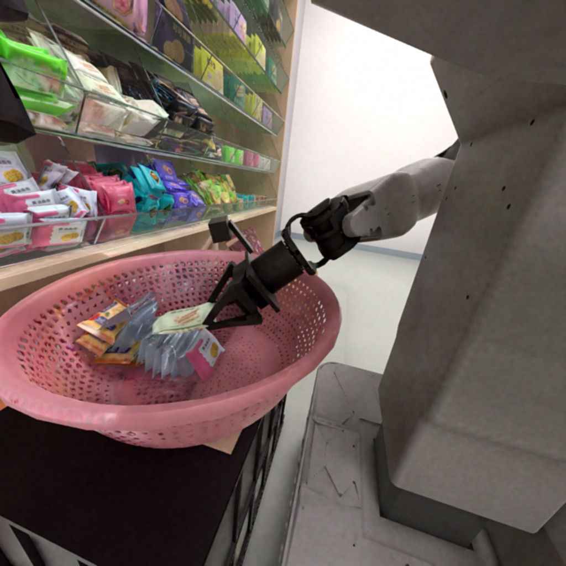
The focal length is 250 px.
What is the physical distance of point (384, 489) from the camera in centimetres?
35.5

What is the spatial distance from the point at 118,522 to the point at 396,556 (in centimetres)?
33.5

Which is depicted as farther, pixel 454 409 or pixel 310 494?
pixel 310 494

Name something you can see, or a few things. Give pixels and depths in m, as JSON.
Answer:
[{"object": "silver packet", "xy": [185, 336], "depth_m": 0.388}, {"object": "pink plastic basket", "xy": [37, 402], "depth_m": 0.167}, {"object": "pale green snack packet", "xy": [194, 320], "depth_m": 0.345}, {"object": "butter cookie packet", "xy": [80, 208], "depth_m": 0.443}]

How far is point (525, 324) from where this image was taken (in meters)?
0.188

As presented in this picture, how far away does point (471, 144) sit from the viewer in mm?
272

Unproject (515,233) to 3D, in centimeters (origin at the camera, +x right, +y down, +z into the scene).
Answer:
(16.4, -3.5, 17.3)

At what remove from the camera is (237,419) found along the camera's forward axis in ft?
0.770

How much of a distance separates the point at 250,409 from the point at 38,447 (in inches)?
9.75

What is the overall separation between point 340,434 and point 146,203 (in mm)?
633

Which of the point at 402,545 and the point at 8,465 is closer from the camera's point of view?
the point at 8,465

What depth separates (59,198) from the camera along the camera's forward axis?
43.4 cm

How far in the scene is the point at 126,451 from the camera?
10.94 inches

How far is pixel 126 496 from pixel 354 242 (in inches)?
14.55

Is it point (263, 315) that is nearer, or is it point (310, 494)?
point (310, 494)

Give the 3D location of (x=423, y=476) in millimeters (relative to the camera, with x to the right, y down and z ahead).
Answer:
(159, 218, 279)

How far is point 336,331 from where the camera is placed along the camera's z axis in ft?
0.904

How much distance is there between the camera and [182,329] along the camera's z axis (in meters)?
0.335
